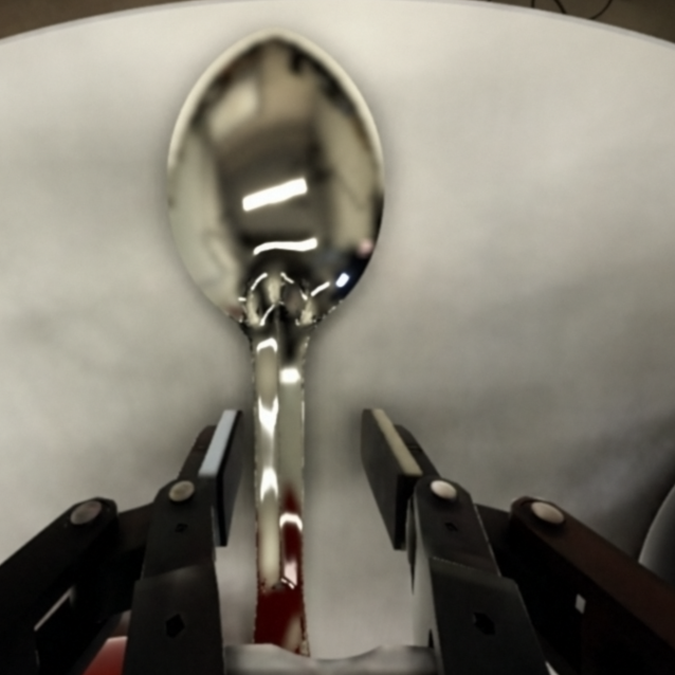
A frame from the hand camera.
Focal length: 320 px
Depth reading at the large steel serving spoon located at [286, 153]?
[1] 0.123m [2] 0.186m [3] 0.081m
[3] 0.081m
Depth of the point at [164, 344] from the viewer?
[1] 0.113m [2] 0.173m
[1] 0.113m
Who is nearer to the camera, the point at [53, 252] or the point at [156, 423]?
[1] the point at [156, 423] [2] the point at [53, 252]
[2] the point at [53, 252]
